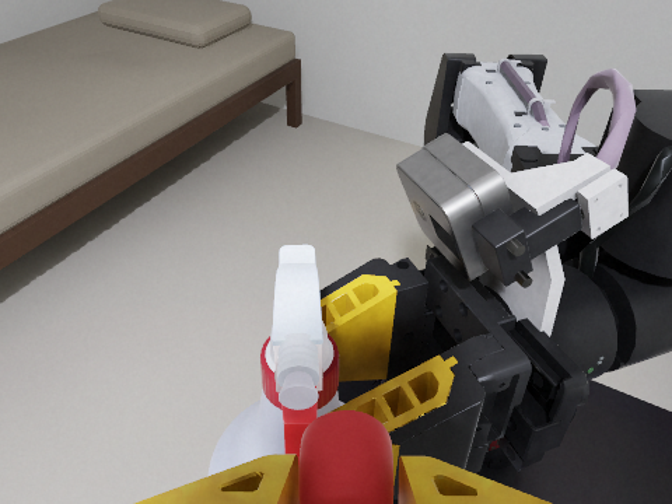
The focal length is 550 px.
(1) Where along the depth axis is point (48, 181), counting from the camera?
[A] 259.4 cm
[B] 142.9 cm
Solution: B
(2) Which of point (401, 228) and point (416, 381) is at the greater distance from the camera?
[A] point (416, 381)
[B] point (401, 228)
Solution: B
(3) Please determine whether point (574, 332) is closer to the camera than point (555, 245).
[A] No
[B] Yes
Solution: A
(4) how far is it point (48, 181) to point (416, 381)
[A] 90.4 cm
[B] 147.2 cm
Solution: B
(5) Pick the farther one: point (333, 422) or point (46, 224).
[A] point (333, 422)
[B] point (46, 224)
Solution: B
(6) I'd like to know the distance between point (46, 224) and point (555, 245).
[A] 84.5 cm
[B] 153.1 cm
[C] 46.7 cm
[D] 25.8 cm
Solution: B
